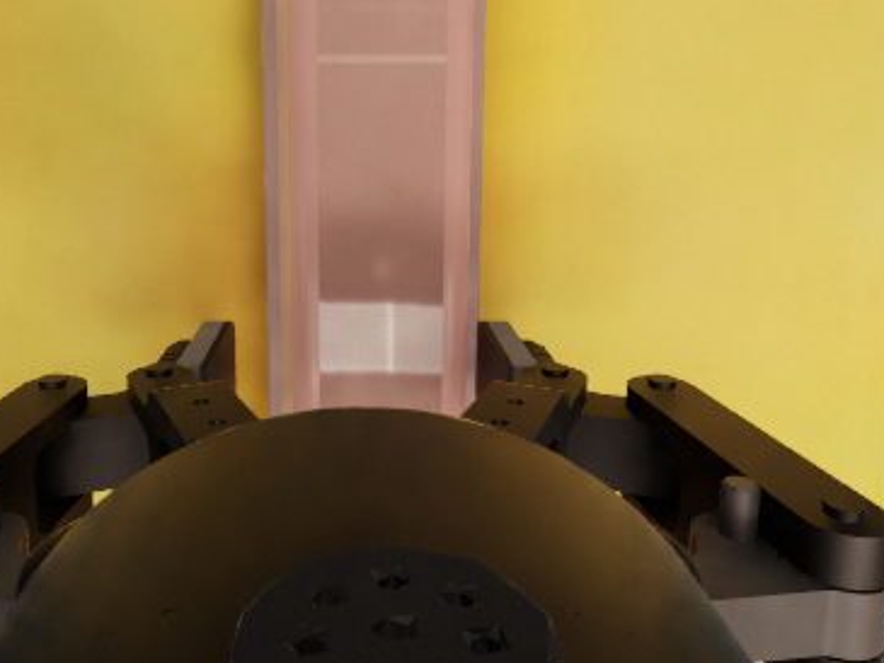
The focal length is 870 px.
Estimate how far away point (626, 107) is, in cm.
21.9
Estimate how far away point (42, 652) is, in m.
0.055
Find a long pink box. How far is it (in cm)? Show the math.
Pixel: (347, 274)
Edge pixels: (263, 116), (484, 116)
Size in pixels = 484 - 263 = 221 px
Actual size ≈ 5.3 cm
Distance = focal length × actual size / size in pixels = 870 × 5.3 / 221 = 20.9 cm
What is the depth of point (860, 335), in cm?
23.3
